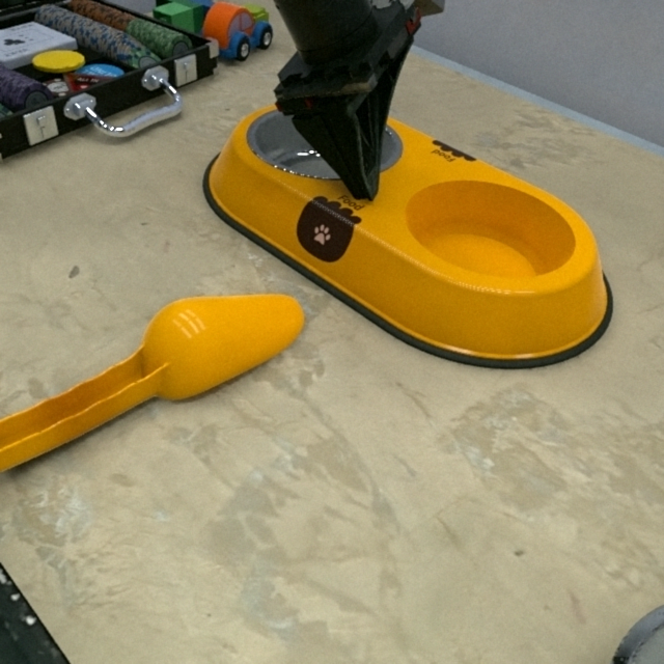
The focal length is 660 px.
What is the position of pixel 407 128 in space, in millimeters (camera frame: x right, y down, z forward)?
(68, -185, 596)

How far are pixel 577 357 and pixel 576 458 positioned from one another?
0.297 feet

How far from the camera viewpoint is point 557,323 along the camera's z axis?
447 millimetres

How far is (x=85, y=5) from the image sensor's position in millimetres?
768

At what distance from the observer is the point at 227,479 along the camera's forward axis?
361mm

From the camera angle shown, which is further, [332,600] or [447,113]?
[447,113]

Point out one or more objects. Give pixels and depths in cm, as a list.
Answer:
- yellow double pet bowl stand (481, 245): 54.3 cm
- yellow scoop (224, 337): 39.2 cm
- black poker chip case (170, 75): 69.8 cm

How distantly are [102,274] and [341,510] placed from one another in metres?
0.26

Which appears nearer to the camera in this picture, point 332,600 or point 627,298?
point 332,600

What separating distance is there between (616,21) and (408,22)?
38.0cm

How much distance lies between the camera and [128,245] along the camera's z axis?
0.51 m

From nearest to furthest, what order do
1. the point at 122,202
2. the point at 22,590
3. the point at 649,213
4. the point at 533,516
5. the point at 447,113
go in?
the point at 22,590, the point at 533,516, the point at 122,202, the point at 649,213, the point at 447,113

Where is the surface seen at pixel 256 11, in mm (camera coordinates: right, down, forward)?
(-92, -389, 800)

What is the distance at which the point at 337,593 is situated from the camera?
319 mm

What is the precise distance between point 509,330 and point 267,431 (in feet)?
0.57

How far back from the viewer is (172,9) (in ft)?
2.66

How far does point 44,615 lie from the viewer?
300 mm

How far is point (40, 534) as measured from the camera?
1.078ft
